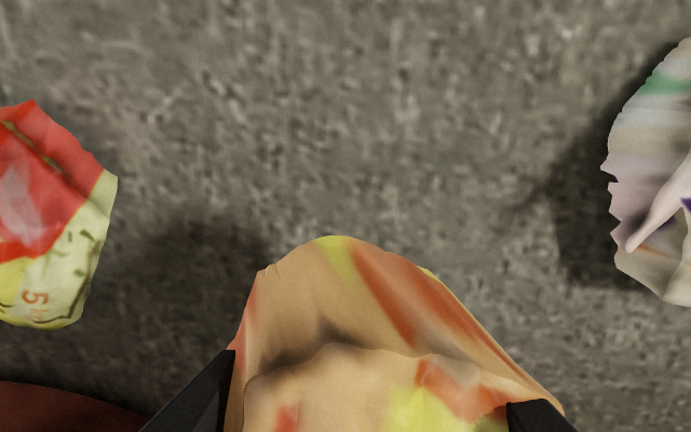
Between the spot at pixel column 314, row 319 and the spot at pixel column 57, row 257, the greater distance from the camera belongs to the spot at pixel column 57, row 257.
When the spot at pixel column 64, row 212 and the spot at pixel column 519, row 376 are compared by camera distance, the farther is the spot at pixel column 64, row 212.
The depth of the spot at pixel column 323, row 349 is 3.3 inches.
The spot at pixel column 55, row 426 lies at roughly 8.6 inches from the camera.
